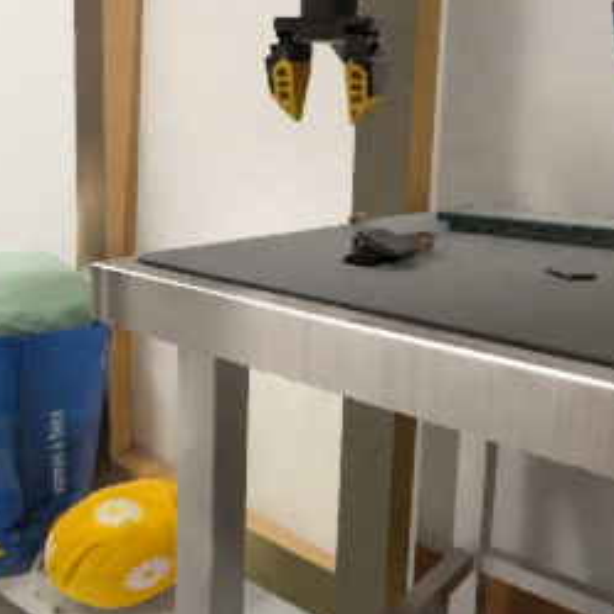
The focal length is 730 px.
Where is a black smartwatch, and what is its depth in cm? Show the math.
Location: (395, 252)
Opposite edges: (356, 231), (410, 258)
Span in pixels = √((410 - 356)² + (258 - 231)²) = 60 px
True span ≈ 4.2 cm
Depth = focal length × true span / span in pixels = 730 × 4.2 / 60 = 51.1 cm
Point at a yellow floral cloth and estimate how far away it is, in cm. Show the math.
Location: (131, 536)
Opposite edges: (110, 486), (110, 609)
Span in pixels = 609 - 486 = 123 px
True span ≈ 16.9 cm
Depth = focal length × true span / span in pixels = 730 × 16.9 / 123 = 100.3 cm
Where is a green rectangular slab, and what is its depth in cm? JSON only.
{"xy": [484, 218], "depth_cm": 66.0}
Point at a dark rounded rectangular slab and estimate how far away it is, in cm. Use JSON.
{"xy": [612, 245], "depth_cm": 60.2}
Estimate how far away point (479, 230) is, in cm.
66.5
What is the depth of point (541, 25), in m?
0.935
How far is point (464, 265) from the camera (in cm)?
51.8
